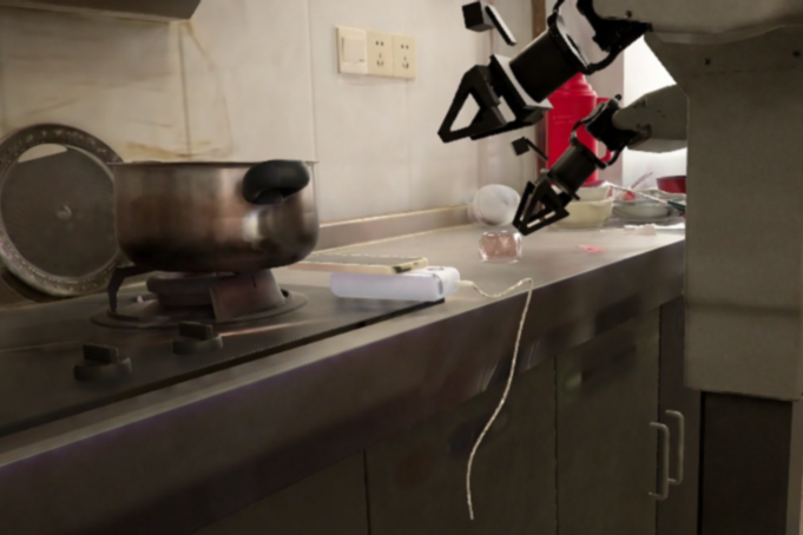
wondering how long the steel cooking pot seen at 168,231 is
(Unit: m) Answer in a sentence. A ruler laid along the steel cooking pot seen at 168,231 would read about 0.212 m.
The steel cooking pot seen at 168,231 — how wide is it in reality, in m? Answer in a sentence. The real width of the steel cooking pot seen at 168,231 is roughly 0.113 m.
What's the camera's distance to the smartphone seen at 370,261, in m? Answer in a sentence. The smartphone seen at 370,261 appears at a camera distance of 1.024 m.
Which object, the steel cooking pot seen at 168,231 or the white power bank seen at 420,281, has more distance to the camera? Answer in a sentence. Of the two, the steel cooking pot seen at 168,231 and the white power bank seen at 420,281, the farther is the white power bank.
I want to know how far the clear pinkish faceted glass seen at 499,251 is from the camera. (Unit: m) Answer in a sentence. The clear pinkish faceted glass seen at 499,251 lies at roughly 1.353 m from the camera.
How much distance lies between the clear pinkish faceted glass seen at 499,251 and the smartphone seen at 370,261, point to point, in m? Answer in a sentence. distance from the clear pinkish faceted glass seen at 499,251 to the smartphone seen at 370,261 is roughly 0.376 m
